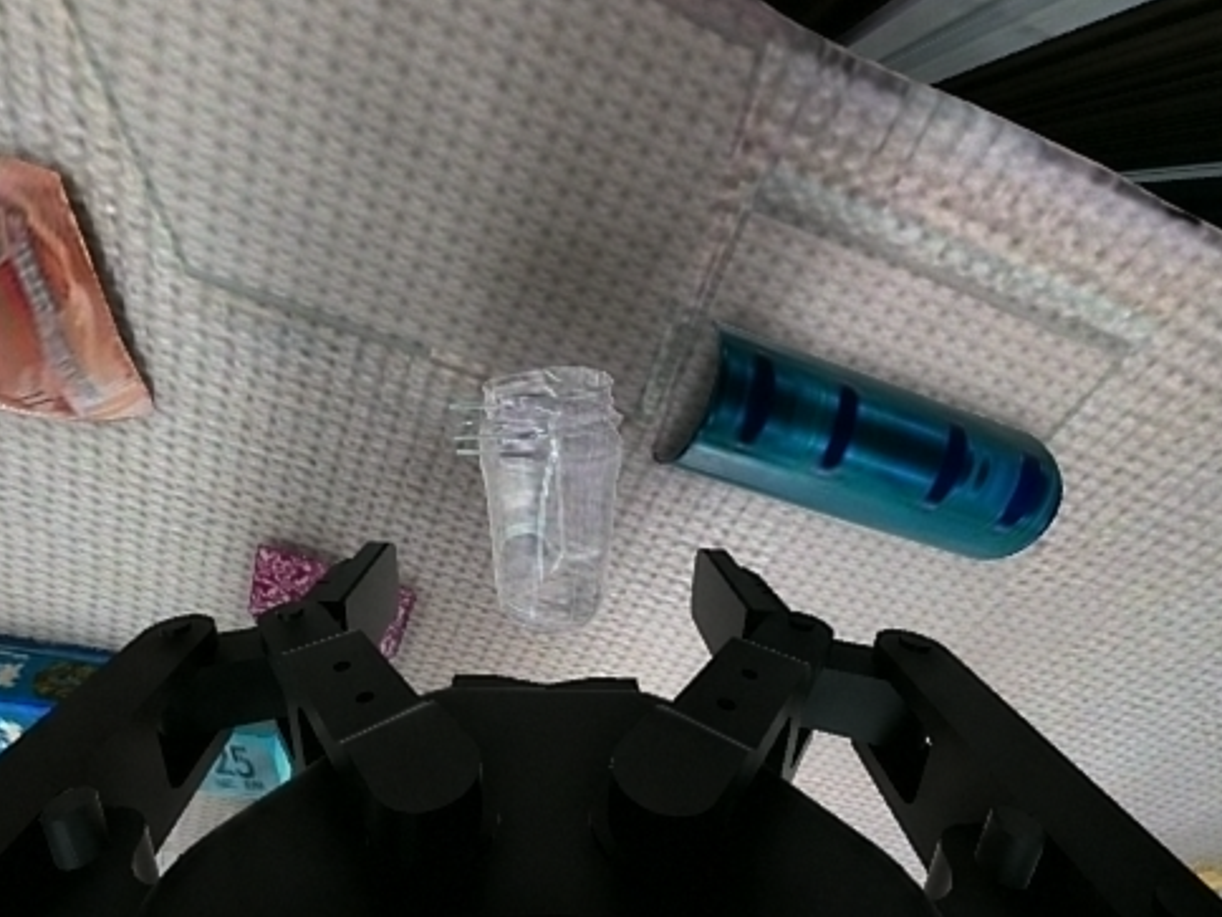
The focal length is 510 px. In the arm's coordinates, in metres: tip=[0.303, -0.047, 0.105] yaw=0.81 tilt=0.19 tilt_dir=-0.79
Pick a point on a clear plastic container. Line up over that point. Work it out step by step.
Clear plastic container: at (541, 428)
Where the gripper would land: (547, 482)
Error right in the image ~ -0.002 m
Error up in the image ~ 0.021 m
Image right, in the arm's axes = (cos(yaw), sin(yaw)) = (cos(0.81), sin(0.81)) = (0.689, 0.724)
Image up, in the arm's axes = (-sin(yaw), cos(yaw)) = (-0.724, 0.689)
Move = error right * image right + error up * image up = -0.002 * (0.689, 0.724) + 0.021 * (-0.724, 0.689) = (-0.017, 0.013) m
Goal = tip + move = (0.303, -0.047) + (-0.017, 0.013) = (0.286, -0.034) m
Length of the move = sqrt((-0.017)**2 + 0.013**2) = 0.021 m
Lined up before moving (within 0.02 m)? 0.021 >= 0.02, so no
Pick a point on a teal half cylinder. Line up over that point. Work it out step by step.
Teal half cylinder: at (887, 443)
Where the gripper would land: (547, 482)
Error right in the image ~ 0.142 m
Error up in the image ~ 0.011 m
Image right, in the arm's axes = (cos(yaw), sin(yaw)) = (cos(0.81), sin(0.81)) = (0.689, 0.724)
Image up, in the arm's axes = (-sin(yaw), cos(yaw)) = (-0.724, 0.689)
Move = error right * image right + error up * image up = 0.142 * (0.689, 0.724) + 0.011 * (-0.724, 0.689) = (0.090, 0.110) m
Goal = tip + move = (0.303, -0.047) + (0.090, 0.110) = (0.393, 0.063) m
Length of the move = sqrt(0.090**2 + 0.110**2) = 0.142 m
Lined up before moving (within 0.02 m)? 0.142 >= 0.02, so no
